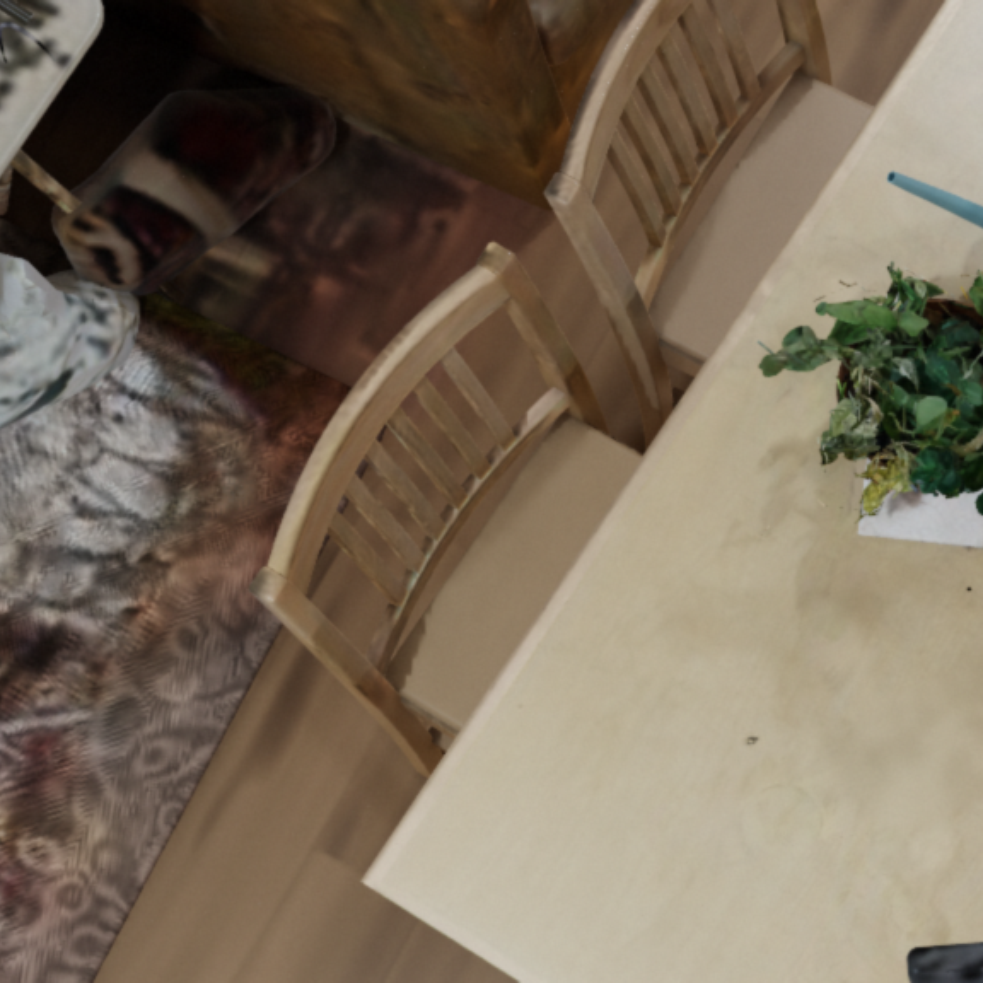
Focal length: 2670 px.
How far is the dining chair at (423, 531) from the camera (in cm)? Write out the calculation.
True size ≈ 47.1 cm
Edges: (331, 671), (559, 329)
Size in the image = √((559 - 331)² + (671 - 329)²) = 411 px
Depth = focal length · true size / size in the image = 2670 · 47.1 / 411 = 306.0 cm
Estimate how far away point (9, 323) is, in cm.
359.2
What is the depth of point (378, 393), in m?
2.889
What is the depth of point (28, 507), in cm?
375.0
